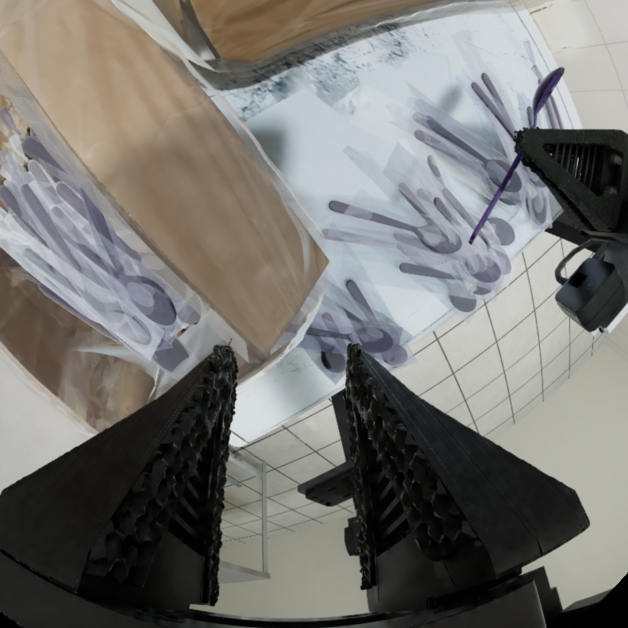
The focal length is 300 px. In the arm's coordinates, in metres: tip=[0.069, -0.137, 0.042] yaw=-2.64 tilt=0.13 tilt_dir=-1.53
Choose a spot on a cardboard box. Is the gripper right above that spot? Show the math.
Cardboard box: at (250, 5)
Where the gripper would land: (281, 258)
Offset right in the picture ≈ -0.020 m
Offset up in the picture ≈ 0.167 m
Picture right, in the arm's axes = (cos(yaw), sin(yaw)) = (cos(-2.64), sin(-2.64)) = (-0.877, -0.481)
Picture up, in the arm's axes = (-sin(yaw), cos(yaw)) = (0.481, -0.877)
Move = offset right · picture right + offset up · picture up = -0.020 · (-0.877, -0.481) + 0.167 · (0.481, -0.877) = (0.098, -0.137) m
Target = tip + move = (0.069, -0.137) + (0.098, -0.137) = (0.167, -0.274) m
Length of the move = √(0.098² + (-0.137)²) = 0.168 m
Lined up (within 0.02 m)? 0.168 ≥ 0.02, so no
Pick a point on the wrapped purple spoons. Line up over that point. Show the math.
Wrapped purple spoons: at (40, 227)
Where the gripper would land: (281, 258)
Offset right in the picture ≈ -0.202 m
Offset up in the picture ≈ 0.027 m
Picture right, in the arm's axes = (cos(yaw), sin(yaw)) = (cos(-2.64), sin(-2.64)) = (-0.877, -0.481)
Picture up, in the arm's axes = (-sin(yaw), cos(yaw)) = (0.481, -0.877)
Move = offset right · picture right + offset up · picture up = -0.202 · (-0.877, -0.481) + 0.027 · (0.481, -0.877) = (0.190, 0.073) m
Target = tip + move = (0.069, -0.137) + (0.190, 0.073) = (0.259, -0.064) m
Length of the move = √(0.190² + 0.073²) = 0.204 m
Lined up already (within 0.02 m)? 0.204 ≥ 0.02, so no
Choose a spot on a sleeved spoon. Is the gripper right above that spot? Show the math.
Sleeved spoon: at (413, 236)
Where the gripper would land: (281, 258)
Offset right in the picture ≈ 0.136 m
Offset up in the picture ≈ -0.007 m, after correcting for the viewing angle (in raw pixels, the point is above the landing spot)
Picture right, in the arm's axes = (cos(yaw), sin(yaw)) = (cos(-2.64), sin(-2.64)) = (-0.877, -0.481)
Picture up, in the arm's axes = (-sin(yaw), cos(yaw)) = (0.481, -0.877)
Move = offset right · picture right + offset up · picture up = 0.136 · (-0.877, -0.481) + (-0.007) · (0.481, -0.877) = (-0.123, -0.059) m
Target = tip + move = (0.069, -0.137) + (-0.123, -0.059) = (-0.054, -0.196) m
Length of the move = √((-0.123)² + (-0.059)²) = 0.136 m
Lined up (within 0.02 m)? 0.136 ≥ 0.02, so no
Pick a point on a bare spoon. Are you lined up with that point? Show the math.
Bare spoon: at (539, 98)
Where the gripper would land: (281, 258)
Offset right in the picture ≈ 0.157 m
Offset up in the picture ≈ 0.122 m
Picture right, in the arm's axes = (cos(yaw), sin(yaw)) = (cos(-2.64), sin(-2.64)) = (-0.877, -0.481)
Picture up, in the arm's axes = (-sin(yaw), cos(yaw)) = (0.481, -0.877)
Move = offset right · picture right + offset up · picture up = 0.157 · (-0.877, -0.481) + 0.122 · (0.481, -0.877) = (-0.079, -0.183) m
Target = tip + move = (0.069, -0.137) + (-0.079, -0.183) = (-0.010, -0.320) m
Length of the move = √((-0.079)² + (-0.183)²) = 0.199 m
Lined up (within 0.02 m)? 0.199 ≥ 0.02, so no
